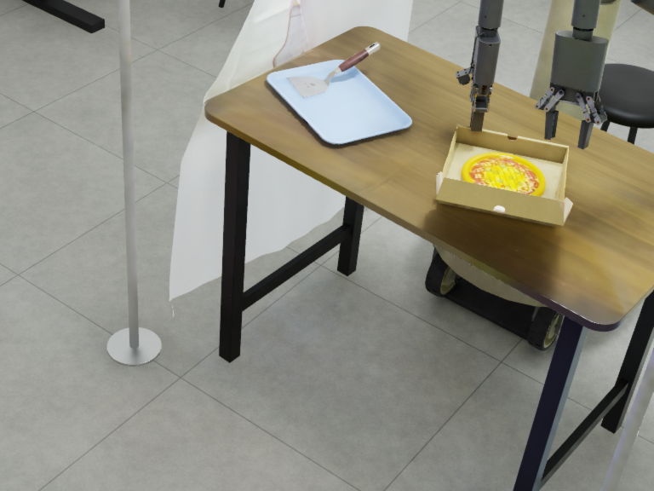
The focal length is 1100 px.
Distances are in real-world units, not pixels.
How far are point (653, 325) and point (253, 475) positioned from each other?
98.8cm

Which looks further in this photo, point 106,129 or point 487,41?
point 106,129

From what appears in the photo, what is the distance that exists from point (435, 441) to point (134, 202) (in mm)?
930

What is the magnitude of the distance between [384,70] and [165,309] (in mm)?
903

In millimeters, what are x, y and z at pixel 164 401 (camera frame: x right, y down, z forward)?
(-401, 386, 2722)

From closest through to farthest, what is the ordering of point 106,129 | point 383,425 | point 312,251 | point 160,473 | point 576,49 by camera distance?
point 576,49 < point 160,473 < point 383,425 < point 312,251 < point 106,129

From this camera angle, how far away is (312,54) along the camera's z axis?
263.9 cm

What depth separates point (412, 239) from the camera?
3325mm

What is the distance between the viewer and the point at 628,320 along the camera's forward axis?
3.11 meters

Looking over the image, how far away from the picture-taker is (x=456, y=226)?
2.15 metres

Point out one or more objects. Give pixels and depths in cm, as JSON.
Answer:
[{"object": "blue tray", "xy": [349, 90], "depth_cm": 251.7}, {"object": "silver spatula", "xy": [305, 89], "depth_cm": 249.7}, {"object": "brown cardboard pizza box", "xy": [558, 210], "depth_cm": 191.5}]

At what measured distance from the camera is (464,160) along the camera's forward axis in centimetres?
232.7

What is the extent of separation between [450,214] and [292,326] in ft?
2.98

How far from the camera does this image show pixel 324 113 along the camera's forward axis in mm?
2430

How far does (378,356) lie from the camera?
9.557 feet

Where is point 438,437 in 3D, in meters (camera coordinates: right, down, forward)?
(0.275, 0.472, 2.708)

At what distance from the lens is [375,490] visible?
100.88 inches

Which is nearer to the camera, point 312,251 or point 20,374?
point 20,374
